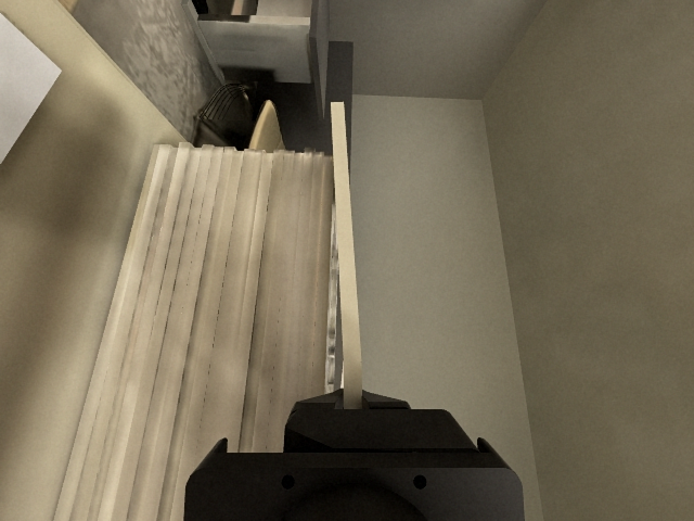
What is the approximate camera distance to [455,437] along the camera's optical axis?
0.077 metres

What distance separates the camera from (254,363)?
0.180 m

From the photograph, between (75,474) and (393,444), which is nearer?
(393,444)

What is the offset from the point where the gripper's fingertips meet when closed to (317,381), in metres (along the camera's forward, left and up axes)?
(0.010, 0.026, 0.006)

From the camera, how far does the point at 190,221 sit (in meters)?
0.204

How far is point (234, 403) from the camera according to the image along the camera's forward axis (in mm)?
170

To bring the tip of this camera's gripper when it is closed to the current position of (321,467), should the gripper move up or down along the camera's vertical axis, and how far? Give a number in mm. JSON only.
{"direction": "up", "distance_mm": 41}

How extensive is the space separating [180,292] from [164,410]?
9.1 cm

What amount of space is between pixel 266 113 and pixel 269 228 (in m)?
1.392

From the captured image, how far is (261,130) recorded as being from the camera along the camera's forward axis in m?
1.232

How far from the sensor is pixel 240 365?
0.177m

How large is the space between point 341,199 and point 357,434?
13.1cm

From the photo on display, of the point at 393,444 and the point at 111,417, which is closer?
the point at 393,444

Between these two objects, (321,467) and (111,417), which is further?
(111,417)

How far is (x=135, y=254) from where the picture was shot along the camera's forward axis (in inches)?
7.68

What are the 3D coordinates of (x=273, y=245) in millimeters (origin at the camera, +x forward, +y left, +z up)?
(203, 69, 14)

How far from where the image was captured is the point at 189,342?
18.1 cm

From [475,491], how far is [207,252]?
0.228 m

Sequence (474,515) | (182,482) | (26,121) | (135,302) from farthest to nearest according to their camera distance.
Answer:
(135,302)
(182,482)
(26,121)
(474,515)

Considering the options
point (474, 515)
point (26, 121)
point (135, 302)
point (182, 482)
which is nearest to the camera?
point (474, 515)

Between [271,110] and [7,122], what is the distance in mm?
1514

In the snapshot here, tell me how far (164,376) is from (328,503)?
0.602 ft

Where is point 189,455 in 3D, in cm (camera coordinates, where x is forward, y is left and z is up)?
(16.2, 11.8, -14.5)

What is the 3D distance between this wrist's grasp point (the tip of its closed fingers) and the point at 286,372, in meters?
0.054

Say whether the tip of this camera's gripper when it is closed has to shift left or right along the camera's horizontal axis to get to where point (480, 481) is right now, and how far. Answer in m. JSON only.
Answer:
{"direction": "right", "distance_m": 0.038}

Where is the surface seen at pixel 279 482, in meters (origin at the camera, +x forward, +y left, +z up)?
(0.066, 0.021, -0.067)

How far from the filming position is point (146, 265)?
0.640ft
